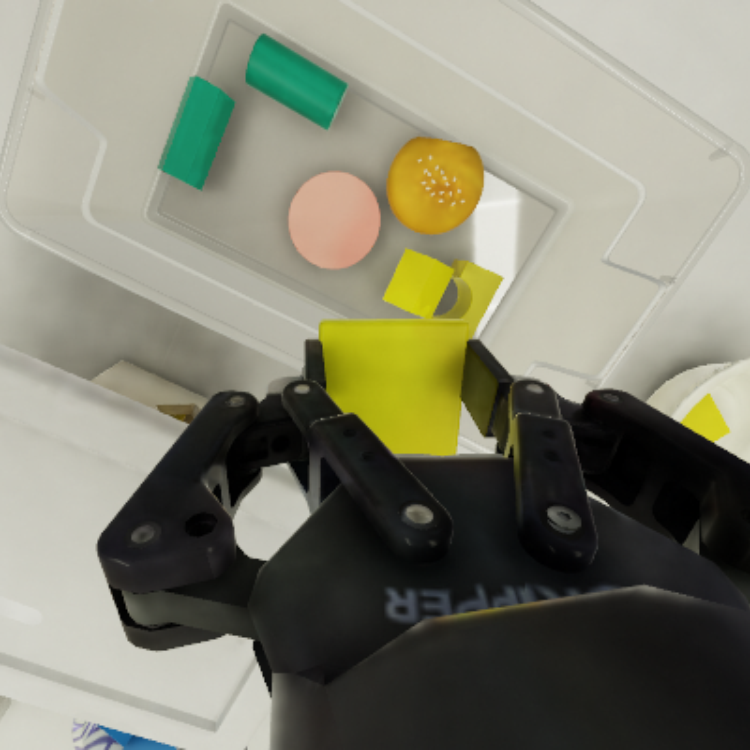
Viewed through the wrist-mounted camera, the toy ham is displaced vertically from the gripper's boresight by 0.038 meters up.
The Euclidean distance from the gripper fingertips to the toy bun is 0.180 meters.
Relative to my fingers, the toy ham is on my left.
The distance between the lens and the toy ham is 0.303 meters.
